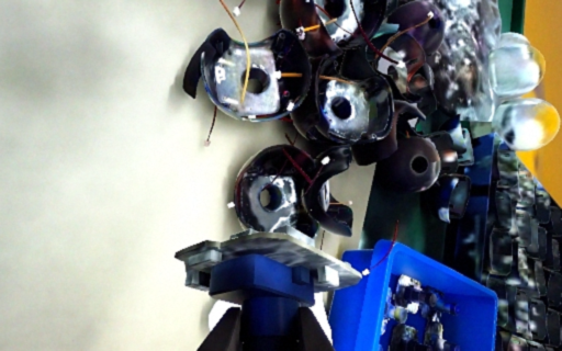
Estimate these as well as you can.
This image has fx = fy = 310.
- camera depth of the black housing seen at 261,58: 0.265 meters
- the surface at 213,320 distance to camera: 0.233 meters
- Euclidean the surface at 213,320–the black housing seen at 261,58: 0.213 meters
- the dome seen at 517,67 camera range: 0.507 meters
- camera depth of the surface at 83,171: 0.205 meters
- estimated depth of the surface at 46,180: 0.193 meters
